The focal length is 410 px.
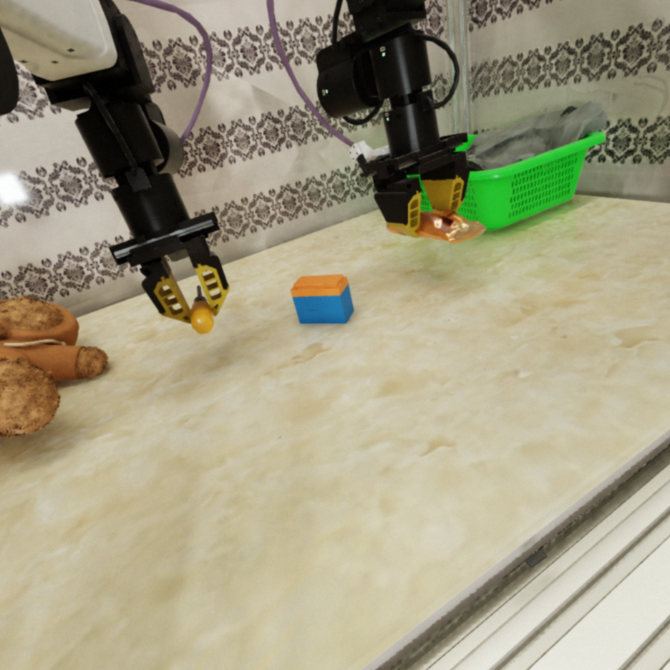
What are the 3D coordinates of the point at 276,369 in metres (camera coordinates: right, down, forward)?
(-0.063, 0.038, 0.440)

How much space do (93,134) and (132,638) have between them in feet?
1.214

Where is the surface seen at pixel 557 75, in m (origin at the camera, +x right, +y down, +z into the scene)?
(0.407, -0.475, 0.740)

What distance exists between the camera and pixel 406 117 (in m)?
0.425

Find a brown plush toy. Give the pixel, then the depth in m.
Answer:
[12, 402], 0.348 m

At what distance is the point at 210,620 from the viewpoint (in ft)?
0.764

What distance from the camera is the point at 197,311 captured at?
0.406 m

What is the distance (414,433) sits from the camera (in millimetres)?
321

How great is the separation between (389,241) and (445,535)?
1.799 ft

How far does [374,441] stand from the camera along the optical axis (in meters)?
0.323

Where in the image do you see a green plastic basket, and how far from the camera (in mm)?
(497,200), 616 mm

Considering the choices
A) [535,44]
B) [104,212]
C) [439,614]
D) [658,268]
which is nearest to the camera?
[439,614]

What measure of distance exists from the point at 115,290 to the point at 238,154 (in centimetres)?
34.0

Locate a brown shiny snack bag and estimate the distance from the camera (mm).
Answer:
[442,220], 464 mm

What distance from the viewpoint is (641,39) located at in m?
0.615

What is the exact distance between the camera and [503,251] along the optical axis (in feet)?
1.898

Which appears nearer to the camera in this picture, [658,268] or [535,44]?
[658,268]

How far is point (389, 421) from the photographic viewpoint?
0.337m

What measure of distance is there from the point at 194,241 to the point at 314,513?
0.855ft

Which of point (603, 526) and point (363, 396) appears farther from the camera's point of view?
point (363, 396)

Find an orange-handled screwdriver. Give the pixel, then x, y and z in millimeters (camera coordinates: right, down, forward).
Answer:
[199,323], at (-132, -11, 396)
